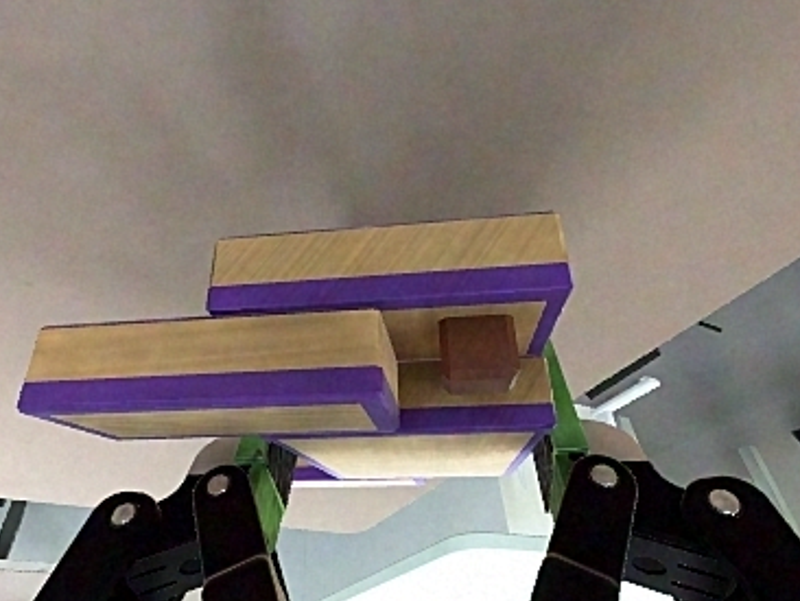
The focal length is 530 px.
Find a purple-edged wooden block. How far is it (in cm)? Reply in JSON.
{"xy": [175, 390], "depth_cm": 8.7}
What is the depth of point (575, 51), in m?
0.16
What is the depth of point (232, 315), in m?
0.09
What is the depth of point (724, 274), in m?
0.24
